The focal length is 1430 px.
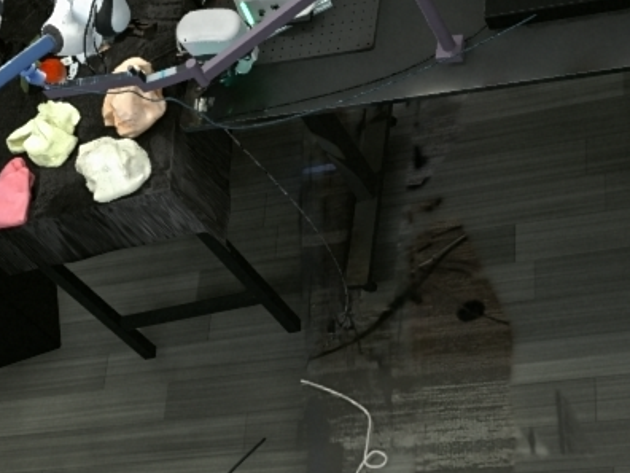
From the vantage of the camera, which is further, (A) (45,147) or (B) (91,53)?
(A) (45,147)

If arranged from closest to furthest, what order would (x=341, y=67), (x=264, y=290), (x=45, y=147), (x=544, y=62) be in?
(x=544, y=62) → (x=341, y=67) → (x=45, y=147) → (x=264, y=290)

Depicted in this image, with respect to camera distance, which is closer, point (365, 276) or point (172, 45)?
point (172, 45)

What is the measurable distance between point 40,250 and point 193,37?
30.08 inches

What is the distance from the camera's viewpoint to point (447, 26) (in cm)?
334.7

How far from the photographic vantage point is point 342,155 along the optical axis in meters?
4.03

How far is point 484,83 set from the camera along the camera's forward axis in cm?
322.1

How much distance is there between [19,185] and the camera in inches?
142.45

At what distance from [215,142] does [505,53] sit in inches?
34.92

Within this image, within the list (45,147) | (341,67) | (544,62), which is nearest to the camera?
(544,62)

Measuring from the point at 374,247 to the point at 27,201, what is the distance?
106.2 cm

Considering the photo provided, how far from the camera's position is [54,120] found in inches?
144.56

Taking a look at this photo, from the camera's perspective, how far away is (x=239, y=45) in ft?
9.74

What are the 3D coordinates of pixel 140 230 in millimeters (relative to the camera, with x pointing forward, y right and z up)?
(3626, -444, 17)

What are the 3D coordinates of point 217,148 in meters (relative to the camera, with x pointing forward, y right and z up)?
(3.778, -0.259, 0.232)

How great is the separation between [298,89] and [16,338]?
152.0 cm

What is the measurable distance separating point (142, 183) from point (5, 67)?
1.997 ft

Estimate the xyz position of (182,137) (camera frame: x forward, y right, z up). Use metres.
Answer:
(3.592, -0.335, 0.249)

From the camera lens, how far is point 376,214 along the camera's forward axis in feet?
13.74

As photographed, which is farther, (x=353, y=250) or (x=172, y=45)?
(x=353, y=250)

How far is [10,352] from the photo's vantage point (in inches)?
177.97

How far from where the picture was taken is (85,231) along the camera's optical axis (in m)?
3.64

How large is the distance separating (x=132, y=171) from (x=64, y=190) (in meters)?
0.23
